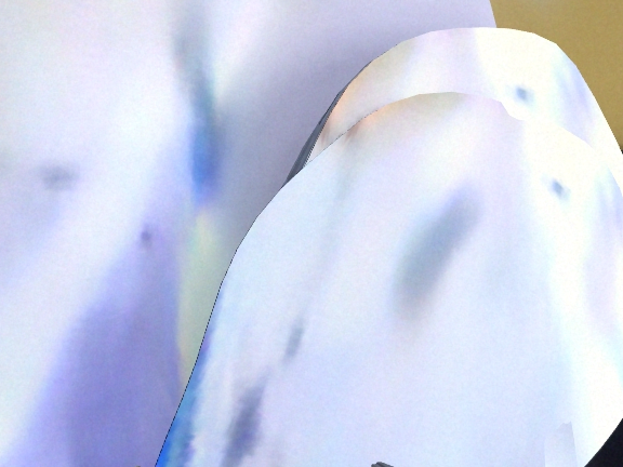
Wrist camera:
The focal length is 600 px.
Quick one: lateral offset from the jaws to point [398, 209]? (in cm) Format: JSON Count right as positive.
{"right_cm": 6}
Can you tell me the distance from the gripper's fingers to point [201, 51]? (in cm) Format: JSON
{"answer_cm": 20}
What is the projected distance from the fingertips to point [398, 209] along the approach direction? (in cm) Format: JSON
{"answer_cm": 12}
